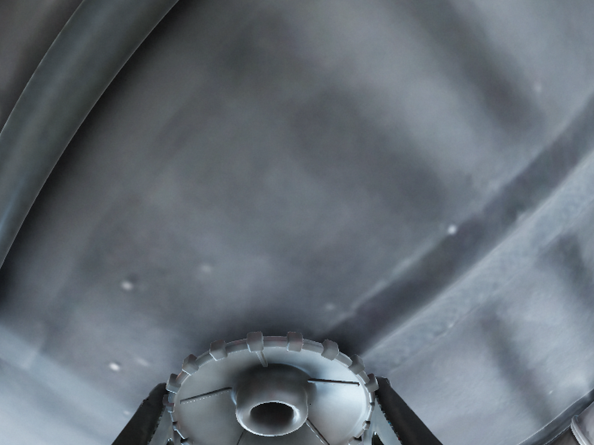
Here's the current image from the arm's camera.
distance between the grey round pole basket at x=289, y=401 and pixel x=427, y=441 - 33 mm
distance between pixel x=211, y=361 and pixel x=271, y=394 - 16 mm
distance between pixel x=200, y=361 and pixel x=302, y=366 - 26 mm
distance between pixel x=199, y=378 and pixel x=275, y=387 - 18 mm
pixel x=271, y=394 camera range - 83 mm
